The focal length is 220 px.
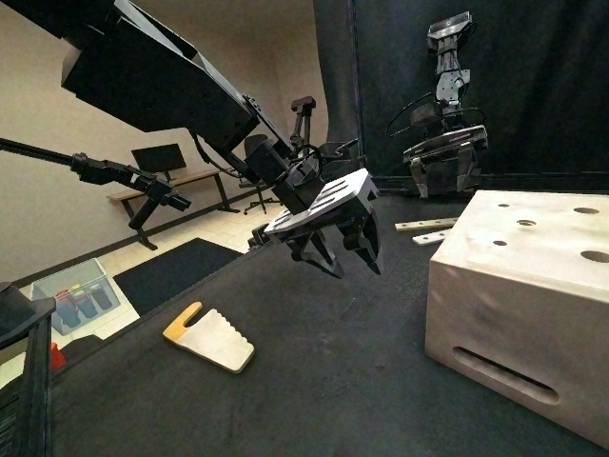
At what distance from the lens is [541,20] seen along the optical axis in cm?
52.7

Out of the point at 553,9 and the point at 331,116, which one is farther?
the point at 331,116

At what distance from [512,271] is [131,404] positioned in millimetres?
406

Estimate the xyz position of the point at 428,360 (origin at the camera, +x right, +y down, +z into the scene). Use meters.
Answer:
(0.136, 0.144, 0.237)

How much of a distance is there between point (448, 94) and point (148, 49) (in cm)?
59.7

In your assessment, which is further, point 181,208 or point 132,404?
point 181,208

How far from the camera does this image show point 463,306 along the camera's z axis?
188 millimetres

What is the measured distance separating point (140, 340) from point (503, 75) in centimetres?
105.9

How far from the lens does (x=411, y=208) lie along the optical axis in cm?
62.0

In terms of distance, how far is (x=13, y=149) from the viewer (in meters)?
0.388

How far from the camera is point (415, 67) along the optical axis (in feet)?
2.376

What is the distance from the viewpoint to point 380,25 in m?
0.719

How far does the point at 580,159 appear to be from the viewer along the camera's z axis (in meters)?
0.578

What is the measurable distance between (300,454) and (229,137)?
0.285 m

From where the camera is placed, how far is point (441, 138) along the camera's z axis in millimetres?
450

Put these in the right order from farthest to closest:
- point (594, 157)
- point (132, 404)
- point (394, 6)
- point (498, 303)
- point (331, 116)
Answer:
point (331, 116), point (394, 6), point (594, 157), point (132, 404), point (498, 303)

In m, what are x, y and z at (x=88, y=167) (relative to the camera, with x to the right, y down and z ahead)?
(-0.461, -0.131, 0.464)
